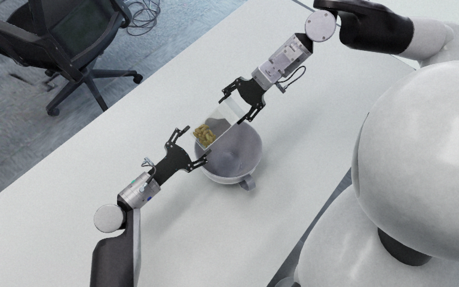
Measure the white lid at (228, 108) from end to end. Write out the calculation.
Actual size ≈ 5.7 cm
Endpoints: (222, 101), (239, 120)
Size in pixels = √((239 - 222)² + (120 - 101)²) = 25 px
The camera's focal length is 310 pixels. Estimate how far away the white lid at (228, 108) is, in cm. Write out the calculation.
Depth = focal length × actual size / size in pixels = 310 × 5.7 / 25 = 70.7 cm
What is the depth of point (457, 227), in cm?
24.6
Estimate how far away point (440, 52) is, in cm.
68.8
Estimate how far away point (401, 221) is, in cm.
28.6
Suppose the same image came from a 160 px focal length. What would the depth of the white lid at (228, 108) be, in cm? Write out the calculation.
Depth = focal length × actual size / size in pixels = 160 × 5.7 / 25 = 36.5 cm
